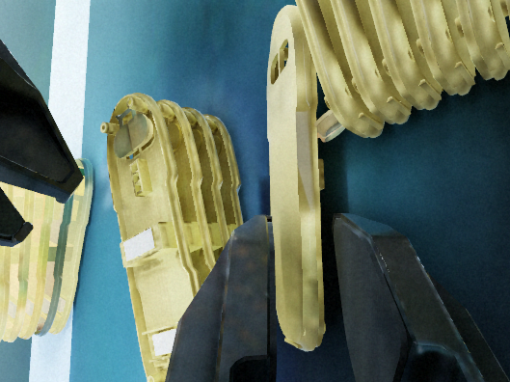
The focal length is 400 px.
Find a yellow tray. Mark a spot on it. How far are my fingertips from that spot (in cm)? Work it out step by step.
Where the fingertips would meet: at (306, 221), depth ≈ 10.7 cm
Yellow tray: at (297, 297), depth ≈ 10.2 cm
Forward = object depth - fingertip depth = 10.2 - 10.7 = -0.5 cm
Right of the fingertips ≈ -0.3 cm
Down from the fingertips ≈ 1.9 cm
Total distance = sqrt(forward^2 + right^2 + down^2) = sqrt((-0.5)^2 + (-0.3)^2 + 1.9^2) = 2.0 cm
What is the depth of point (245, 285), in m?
0.07
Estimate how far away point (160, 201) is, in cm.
12.7
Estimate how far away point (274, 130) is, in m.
0.12
